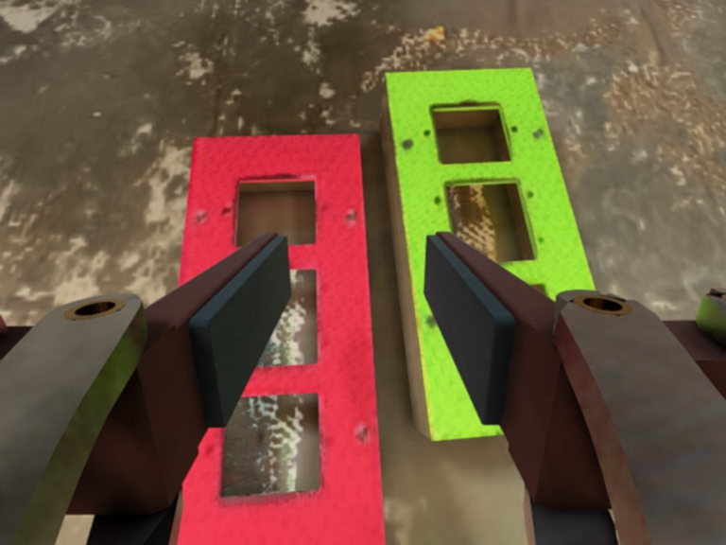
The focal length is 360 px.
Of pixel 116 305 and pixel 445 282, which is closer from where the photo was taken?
pixel 116 305

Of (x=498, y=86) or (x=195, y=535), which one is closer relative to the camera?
(x=195, y=535)

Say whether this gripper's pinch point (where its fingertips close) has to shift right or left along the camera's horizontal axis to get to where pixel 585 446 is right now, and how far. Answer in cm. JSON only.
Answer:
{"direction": "right", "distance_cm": 2.9}

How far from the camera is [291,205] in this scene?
200 millimetres

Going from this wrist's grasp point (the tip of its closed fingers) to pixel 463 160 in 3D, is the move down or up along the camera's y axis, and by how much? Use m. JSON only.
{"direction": "up", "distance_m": 0.064}

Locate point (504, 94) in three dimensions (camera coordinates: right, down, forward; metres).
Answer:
(0.075, -0.095, 0.191)

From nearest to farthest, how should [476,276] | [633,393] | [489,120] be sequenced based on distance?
[633,393] → [476,276] → [489,120]

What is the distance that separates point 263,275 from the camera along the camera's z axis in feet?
0.268

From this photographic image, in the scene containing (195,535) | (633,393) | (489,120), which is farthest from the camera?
(489,120)

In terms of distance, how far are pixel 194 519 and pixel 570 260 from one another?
0.600 ft

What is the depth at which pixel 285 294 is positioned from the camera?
4.11 inches

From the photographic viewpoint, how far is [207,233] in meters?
0.161

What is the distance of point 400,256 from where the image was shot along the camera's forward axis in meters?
0.182

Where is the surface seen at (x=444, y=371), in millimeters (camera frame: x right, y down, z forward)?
(33, 40, 145)

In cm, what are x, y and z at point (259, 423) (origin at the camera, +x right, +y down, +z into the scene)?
(-4.7, 6.9, 16.5)

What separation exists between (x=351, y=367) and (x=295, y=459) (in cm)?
5.4

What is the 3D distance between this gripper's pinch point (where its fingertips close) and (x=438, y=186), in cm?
8.1

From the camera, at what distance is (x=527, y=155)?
0.179 metres

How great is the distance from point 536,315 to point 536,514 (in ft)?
0.084

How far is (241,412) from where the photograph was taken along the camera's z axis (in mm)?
166

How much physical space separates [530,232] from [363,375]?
0.329ft

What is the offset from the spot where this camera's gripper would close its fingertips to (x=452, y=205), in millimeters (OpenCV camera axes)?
(52, -35, 91)

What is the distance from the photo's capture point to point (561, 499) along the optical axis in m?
0.046

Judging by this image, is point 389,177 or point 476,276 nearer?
point 476,276

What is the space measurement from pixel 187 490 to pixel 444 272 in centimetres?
12.3

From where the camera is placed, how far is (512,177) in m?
0.175

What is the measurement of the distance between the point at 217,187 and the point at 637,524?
0.586 feet
